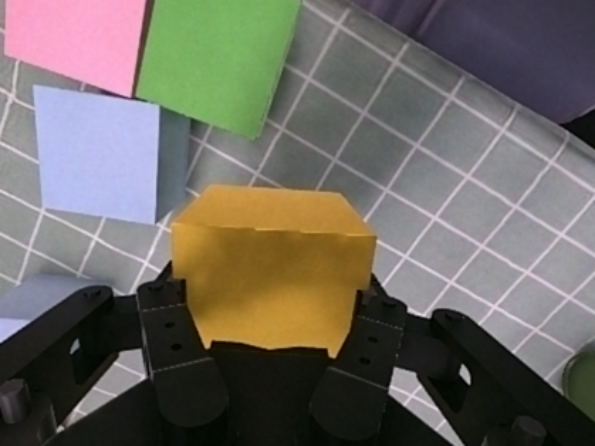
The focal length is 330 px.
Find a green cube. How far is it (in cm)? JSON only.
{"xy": [219, 81], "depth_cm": 17.8}
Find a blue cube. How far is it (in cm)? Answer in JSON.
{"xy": [115, 168], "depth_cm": 19.4}
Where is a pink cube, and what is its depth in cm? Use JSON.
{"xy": [81, 14], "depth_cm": 17.0}
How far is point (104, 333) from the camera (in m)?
0.10
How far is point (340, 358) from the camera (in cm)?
7.5
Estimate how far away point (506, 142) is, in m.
0.25
